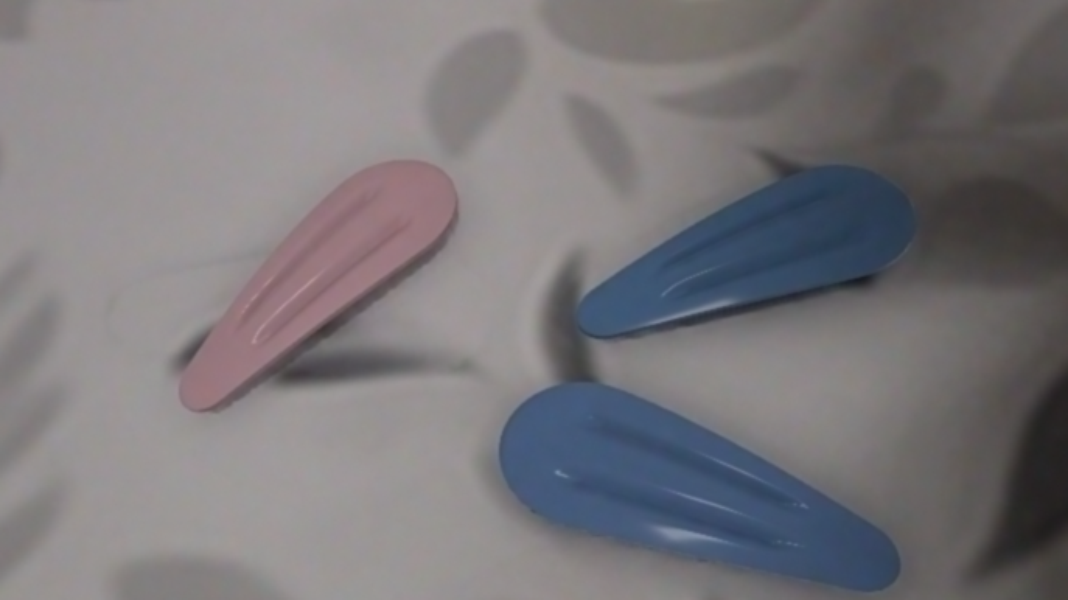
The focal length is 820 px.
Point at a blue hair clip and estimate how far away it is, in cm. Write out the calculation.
Location: (697, 491)
Edges: (502, 435), (879, 529)
Apparent size = √((879 - 502)² + (529 - 435)²) = 389 px
Physical size ≈ 4.3 cm
Depth = focal length × physical size / apparent size = 820 × 4.3 / 389 = 9.1 cm
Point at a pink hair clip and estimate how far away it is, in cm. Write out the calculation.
Location: (338, 260)
Edges: (189, 362), (444, 172)
Apparent size = √((444 - 189)² + (362 - 172)²) = 318 px
Physical size ≈ 4.1 cm
Depth = focal length × physical size / apparent size = 820 × 4.1 / 318 = 10.6 cm
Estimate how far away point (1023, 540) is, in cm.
8.8
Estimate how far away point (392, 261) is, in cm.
10.3
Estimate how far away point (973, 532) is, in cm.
8.9
